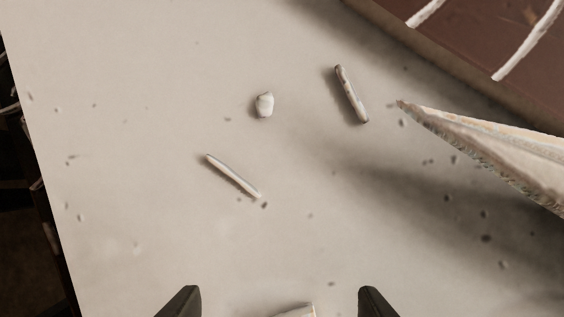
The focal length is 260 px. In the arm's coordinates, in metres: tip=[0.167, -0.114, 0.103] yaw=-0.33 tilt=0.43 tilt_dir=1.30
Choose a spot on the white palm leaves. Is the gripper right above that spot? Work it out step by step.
White palm leaves: at (536, 174)
Where the gripper would land: (282, 248)
Gap right in the picture ≈ 0.105 m
Gap up in the picture ≈ 0.045 m
Picture right, in the arm's axes = (cos(yaw), sin(yaw)) = (cos(-0.33), sin(-0.33)) = (0.946, -0.324)
Picture up, in the arm's axes = (-sin(yaw), cos(yaw)) = (0.324, 0.946)
Move = gap right × picture right + gap up × picture up = 0.105 × (0.946, -0.324) + 0.045 × (0.324, 0.946) = (0.114, 0.009) m
New position = tip + move = (0.167, -0.114) + (0.114, 0.009) = (0.281, -0.105) m
Distance to move = √(0.114² + 0.009²) = 0.114 m
Lined up (within 0.02 m)? 0.114 ≥ 0.02, so no
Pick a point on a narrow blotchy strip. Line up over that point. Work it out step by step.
Narrow blotchy strip: at (356, 108)
Where the gripper would land: (282, 248)
Gap right in the picture ≈ 0.039 m
Gap up in the picture ≈ 0.078 m
Picture right, in the arm's axes = (cos(yaw), sin(yaw)) = (cos(-0.33), sin(-0.33)) = (0.946, -0.324)
Picture up, in the arm's axes = (-sin(yaw), cos(yaw)) = (0.324, 0.946)
Move = gap right × picture right + gap up × picture up = 0.039 × (0.946, -0.324) + 0.078 × (0.324, 0.946) = (0.062, 0.061) m
New position = tip + move = (0.167, -0.114) + (0.062, 0.061) = (0.229, -0.053) m
Distance to move = √(0.062² + 0.061²) = 0.087 m
Lined up before the move (within 0.02 m)? 0.087 ≥ 0.02, so no
